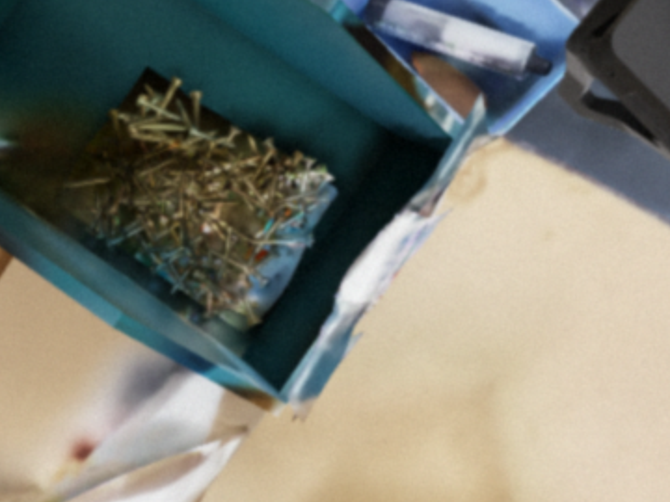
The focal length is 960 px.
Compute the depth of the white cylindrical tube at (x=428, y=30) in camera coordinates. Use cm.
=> Approx. 46.8 cm
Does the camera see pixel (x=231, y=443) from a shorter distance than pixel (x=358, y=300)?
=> Nope
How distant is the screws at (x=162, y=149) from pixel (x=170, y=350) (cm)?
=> Approx. 11.8 cm
